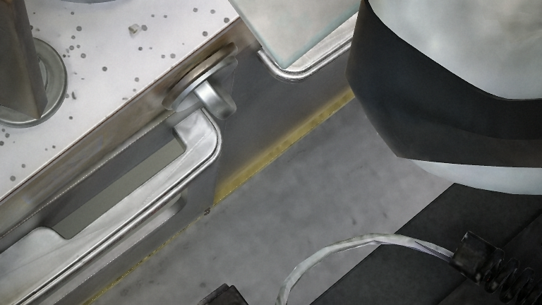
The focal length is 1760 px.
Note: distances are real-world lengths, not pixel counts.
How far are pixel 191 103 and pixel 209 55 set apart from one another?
0.033m

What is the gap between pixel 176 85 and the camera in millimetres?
1034

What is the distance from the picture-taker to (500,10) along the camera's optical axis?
1.534 feet

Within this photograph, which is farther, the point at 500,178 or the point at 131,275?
the point at 131,275

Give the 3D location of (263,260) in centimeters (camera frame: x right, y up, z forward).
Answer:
(-0.7, -9.5, 155.5)

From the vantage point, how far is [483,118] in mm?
459

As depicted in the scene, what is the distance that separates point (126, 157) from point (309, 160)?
0.481 metres

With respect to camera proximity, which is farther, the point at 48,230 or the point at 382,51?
the point at 48,230

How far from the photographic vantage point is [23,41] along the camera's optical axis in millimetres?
632

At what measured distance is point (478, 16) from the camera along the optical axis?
469 millimetres

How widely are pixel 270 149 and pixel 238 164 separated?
0.056m

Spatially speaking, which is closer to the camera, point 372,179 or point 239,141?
point 239,141

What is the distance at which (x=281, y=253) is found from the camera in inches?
61.32

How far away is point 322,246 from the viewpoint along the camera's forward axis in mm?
1561

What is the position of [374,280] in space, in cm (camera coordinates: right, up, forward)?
(4.9, -6.1, 83.9)

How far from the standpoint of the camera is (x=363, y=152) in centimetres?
158.4

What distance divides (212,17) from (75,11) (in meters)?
0.079
